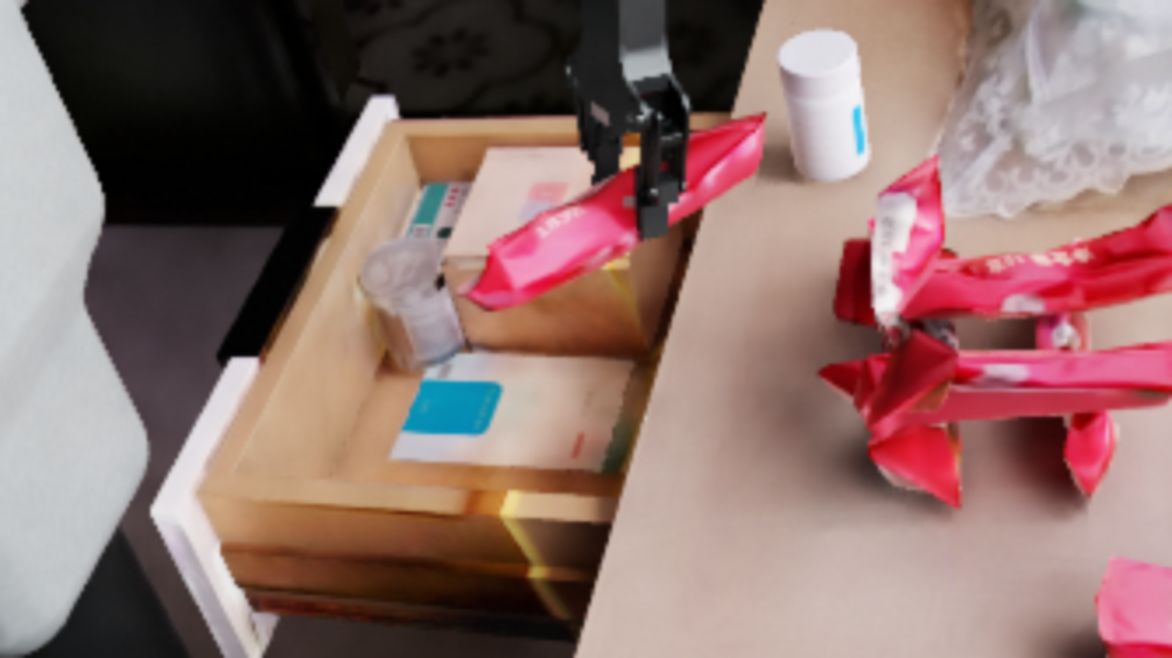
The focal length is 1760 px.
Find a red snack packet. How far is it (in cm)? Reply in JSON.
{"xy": [558, 232], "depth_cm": 88.6}
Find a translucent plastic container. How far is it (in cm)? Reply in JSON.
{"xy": [428, 330], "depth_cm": 120.4}
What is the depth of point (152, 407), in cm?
251.1
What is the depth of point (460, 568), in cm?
100.3
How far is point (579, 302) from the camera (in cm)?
116.7
